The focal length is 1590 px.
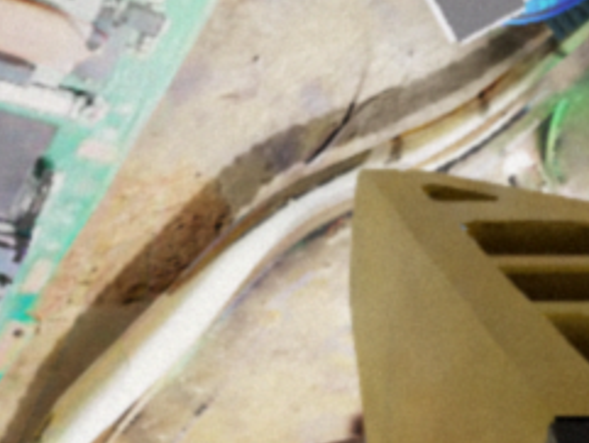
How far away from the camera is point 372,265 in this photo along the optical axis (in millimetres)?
129

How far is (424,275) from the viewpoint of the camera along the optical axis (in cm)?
10.7

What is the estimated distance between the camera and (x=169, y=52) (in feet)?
0.943

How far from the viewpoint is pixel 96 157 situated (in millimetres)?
299

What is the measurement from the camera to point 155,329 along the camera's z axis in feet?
1.065

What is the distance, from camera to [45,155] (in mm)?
296
